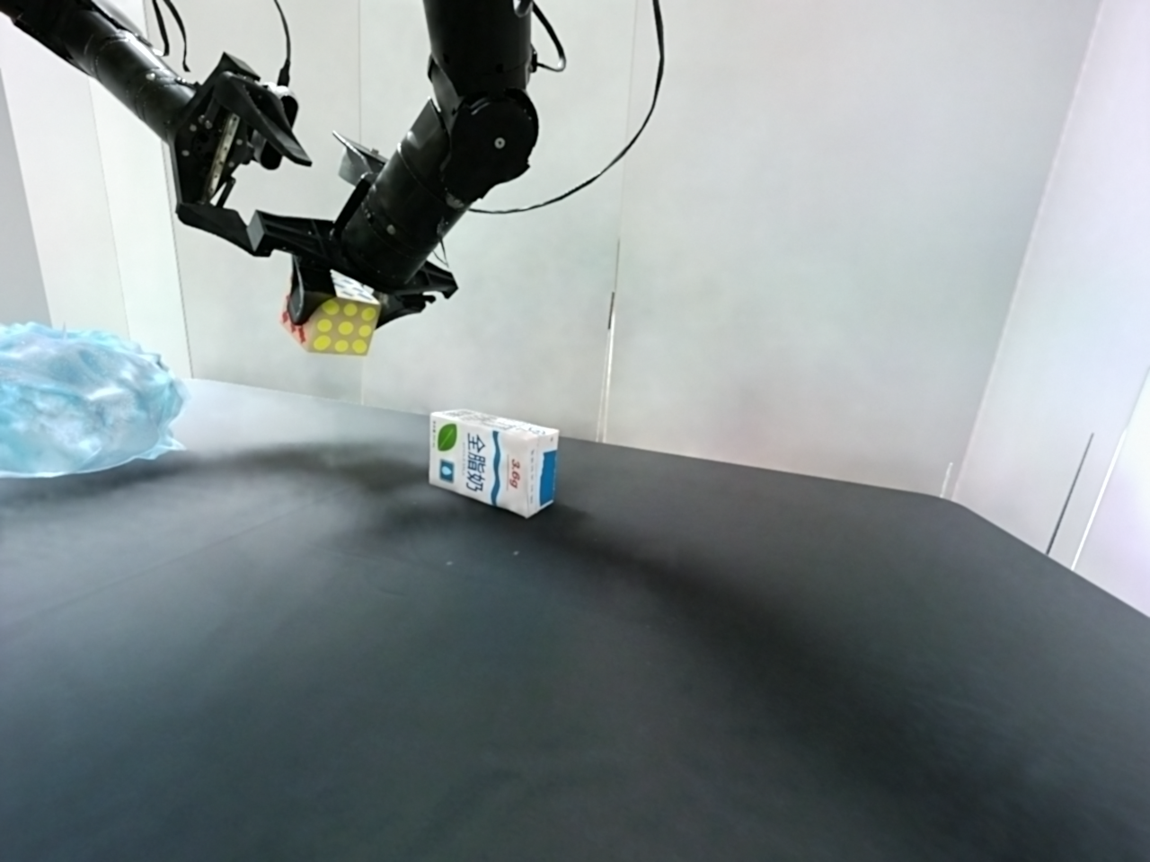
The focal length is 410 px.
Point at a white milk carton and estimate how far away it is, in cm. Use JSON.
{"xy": [475, 458], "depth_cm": 33.2}
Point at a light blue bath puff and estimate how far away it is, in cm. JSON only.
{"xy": [70, 382], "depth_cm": 29.6}
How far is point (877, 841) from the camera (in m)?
0.122
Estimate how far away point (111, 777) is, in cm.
12.1
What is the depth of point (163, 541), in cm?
24.1
